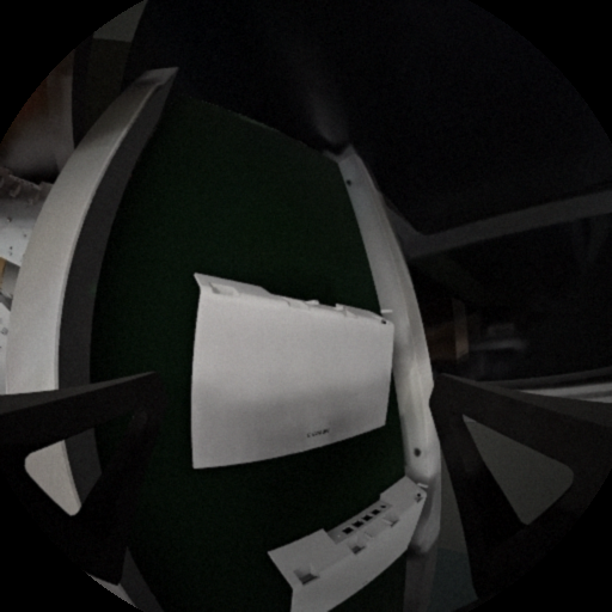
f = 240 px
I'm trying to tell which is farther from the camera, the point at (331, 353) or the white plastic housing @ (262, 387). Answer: the point at (331, 353)
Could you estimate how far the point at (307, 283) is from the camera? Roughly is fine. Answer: 26 centimetres
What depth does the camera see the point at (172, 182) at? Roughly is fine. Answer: 19 centimetres
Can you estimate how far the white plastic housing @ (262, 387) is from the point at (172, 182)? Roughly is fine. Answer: 21 centimetres
